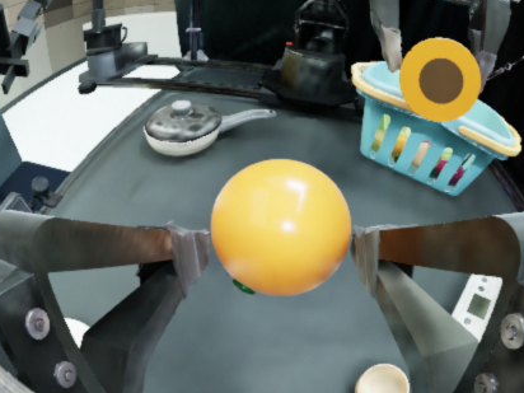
Compared with the jaws, the cookware is off to the left.
Relative to the camera, the cookware sits at a depth of 327 millimeters.
From the hand camera's perspective, the teal basket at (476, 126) is offset from the gripper centerline by 60 millimeters up.
I can touch the frying pan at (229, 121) with my fingertips by moving 90 millimeters left, 61 millimeters up and 286 millimeters forward.
To bring the jaws onto the cookware vertically in the wrist view, the gripper should travel 59 millimeters up.
Projected onto the approach axis, the distance from the fingertips to the teal basket comes to 168 millimeters.
Laterally, the teal basket lies away from the gripper tips by 226 millimeters right.
